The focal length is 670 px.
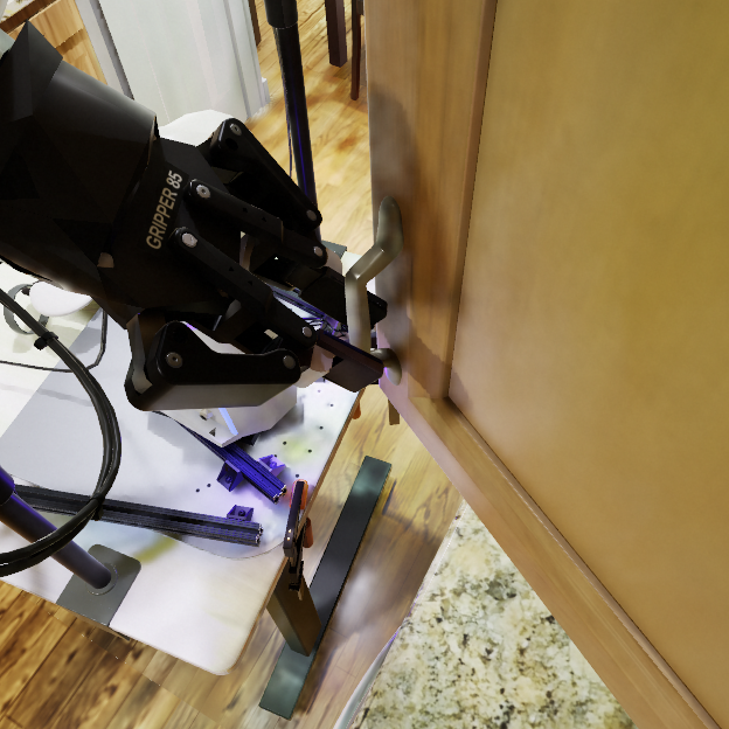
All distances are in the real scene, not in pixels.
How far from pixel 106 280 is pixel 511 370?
150mm

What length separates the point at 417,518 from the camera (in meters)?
1.80

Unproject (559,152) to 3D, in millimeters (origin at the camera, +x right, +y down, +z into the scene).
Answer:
(51, -56, 178)

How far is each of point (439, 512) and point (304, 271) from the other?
1597 mm

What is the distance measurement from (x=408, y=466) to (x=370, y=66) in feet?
5.63

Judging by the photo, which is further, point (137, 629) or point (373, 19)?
point (137, 629)

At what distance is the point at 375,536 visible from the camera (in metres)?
1.78

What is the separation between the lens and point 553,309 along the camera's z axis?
21.5 centimetres

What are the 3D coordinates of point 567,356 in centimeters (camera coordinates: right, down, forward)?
(6.6, -0.2, 22.1)

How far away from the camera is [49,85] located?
0.21 metres

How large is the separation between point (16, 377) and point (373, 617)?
40.72 inches

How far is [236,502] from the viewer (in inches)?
35.60

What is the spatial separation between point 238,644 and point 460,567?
286mm

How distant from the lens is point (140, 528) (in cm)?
89.7

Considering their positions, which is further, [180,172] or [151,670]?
[151,670]

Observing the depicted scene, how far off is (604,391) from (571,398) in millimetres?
20

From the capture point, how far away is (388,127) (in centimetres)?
23.3

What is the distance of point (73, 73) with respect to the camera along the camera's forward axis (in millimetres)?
215

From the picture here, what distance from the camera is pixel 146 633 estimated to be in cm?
82.1

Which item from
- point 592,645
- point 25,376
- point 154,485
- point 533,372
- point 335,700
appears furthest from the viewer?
point 335,700

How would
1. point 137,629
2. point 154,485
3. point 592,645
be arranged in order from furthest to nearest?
point 154,485 → point 137,629 → point 592,645

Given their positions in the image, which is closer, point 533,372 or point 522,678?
point 533,372

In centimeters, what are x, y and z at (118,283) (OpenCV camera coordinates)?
(-8.2, -2.7, 22.4)
